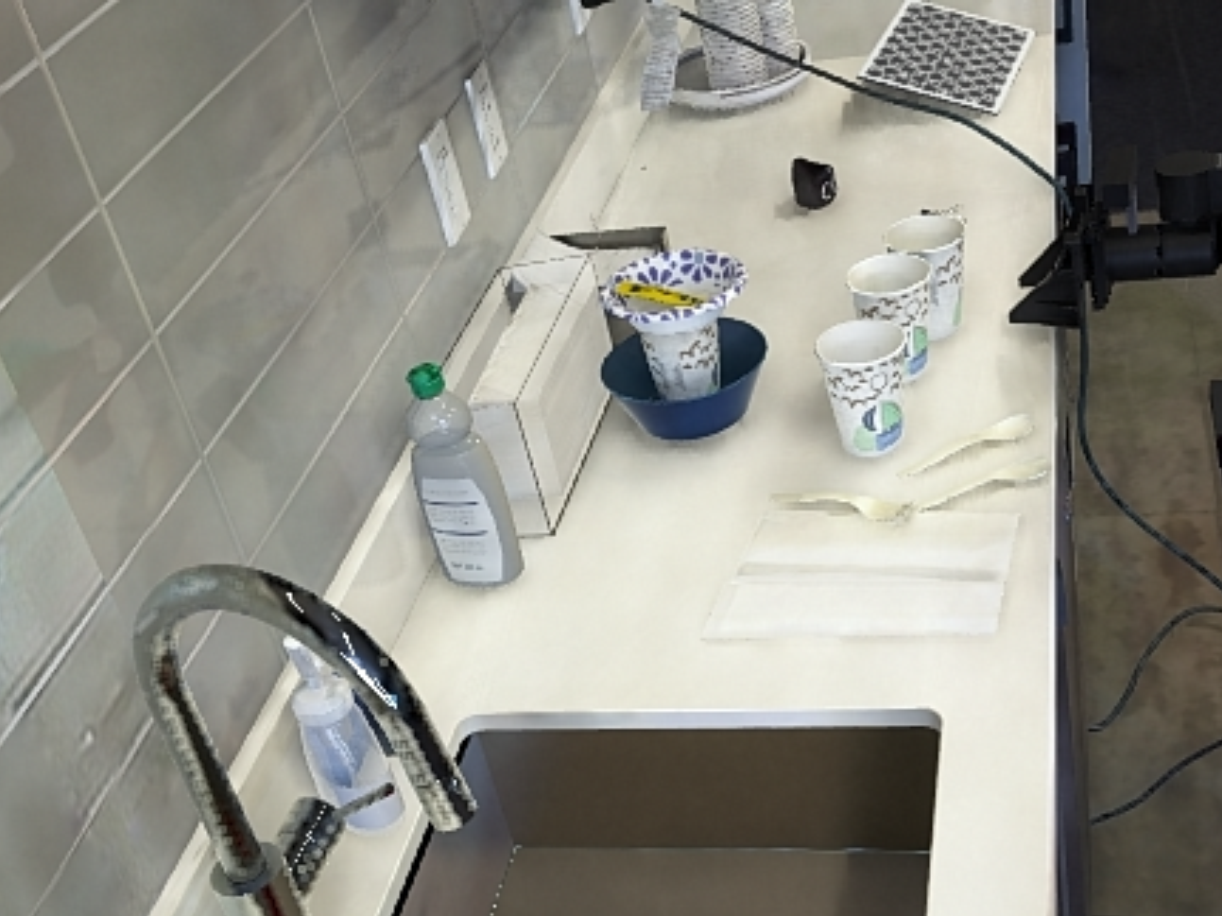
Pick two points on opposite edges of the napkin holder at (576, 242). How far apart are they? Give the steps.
Physical size: about 13.3 cm
Edge pixels: (555, 239), (668, 239)
Size in pixels = 668 - 555 = 113 px
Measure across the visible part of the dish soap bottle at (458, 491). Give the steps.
Physical size: about 8.3 cm
Edge pixels: (419, 504), (501, 477)
Size in pixels = sqrt((501 - 419)^2 + (504 - 477)^2) = 86 px
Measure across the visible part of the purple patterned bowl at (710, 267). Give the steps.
Physical size: about 14.7 cm
Edge pixels: (601, 292), (740, 292)
Size in pixels = 740 - 601 = 139 px
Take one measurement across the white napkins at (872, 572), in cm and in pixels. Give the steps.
Physical size: about 24.8 cm
Edge pixels: (731, 575), (1008, 570)
Size in pixels = sqrt((1008 - 731)^2 + (575 - 570)^2) = 277 px
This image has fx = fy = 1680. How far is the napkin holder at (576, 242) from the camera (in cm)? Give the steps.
Distance = focal length * physical size / size in pixels = 1680 * 13.3 / 113 = 197.7 cm
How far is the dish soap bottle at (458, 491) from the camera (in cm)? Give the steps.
Distance = focal length * physical size / size in pixels = 1680 * 8.3 / 86 = 162.1 cm
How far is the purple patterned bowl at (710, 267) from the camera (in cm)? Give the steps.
Distance = focal length * physical size / size in pixels = 1680 * 14.7 / 139 = 177.7 cm
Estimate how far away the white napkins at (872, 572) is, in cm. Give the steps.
Distance = focal length * physical size / size in pixels = 1680 * 24.8 / 277 = 150.4 cm
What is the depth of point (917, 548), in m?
1.511
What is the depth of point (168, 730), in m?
1.086
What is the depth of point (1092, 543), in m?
2.878
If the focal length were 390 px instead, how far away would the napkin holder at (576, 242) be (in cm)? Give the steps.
Distance = focal length * physical size / size in pixels = 390 * 13.3 / 113 = 45.9 cm
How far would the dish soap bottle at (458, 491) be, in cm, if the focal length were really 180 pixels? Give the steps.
Distance = focal length * physical size / size in pixels = 180 * 8.3 / 86 = 17.4 cm
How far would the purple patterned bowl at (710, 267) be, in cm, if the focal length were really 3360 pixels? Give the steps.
Distance = focal length * physical size / size in pixels = 3360 * 14.7 / 139 = 355.3 cm
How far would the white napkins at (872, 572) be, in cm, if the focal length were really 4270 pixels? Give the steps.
Distance = focal length * physical size / size in pixels = 4270 * 24.8 / 277 = 382.3 cm
